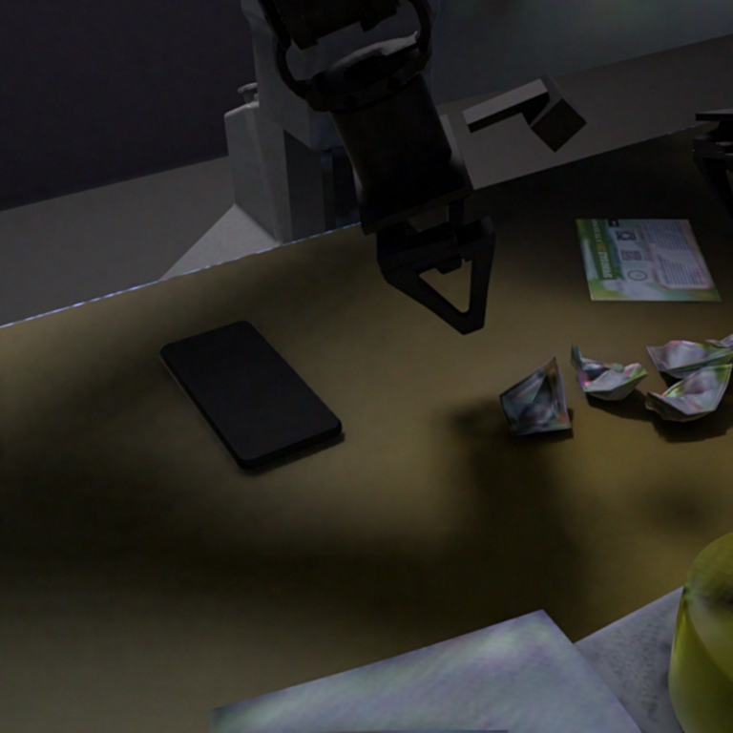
- How far is it from pixel [538, 480] over to pixel [216, 715] (meters)? A rough figure will do.
- roughly 0.37 m
- Which object lies further away from the lens, the phone at pixel [247, 422] or pixel [216, 715]?
- the phone at pixel [247, 422]
- Could you tell me how far apart the phone at pixel [247, 422] and pixel [486, 253] really are (meters)? A rough figure will do.
- roughly 0.21 m
- How far away from the viewer does pixel [667, 295] sit (meters)? A rough figure will do.
- roughly 0.78 m
- Out of pixel [486, 253] and pixel [297, 365], which is closer in?
- pixel [486, 253]
- Tell me the distance from the camera to pixel [129, 263]. I need it in meters. A rough figure will do.
- roughly 2.40 m
- depth check: pixel [538, 480] beyond pixel [176, 621]? Write 1 for yes and 0 for no.
- 1
- Work out how far pixel [297, 365] is from pixel [176, 621]. I need it in meters. A rough figure will do.
- roughly 0.24 m
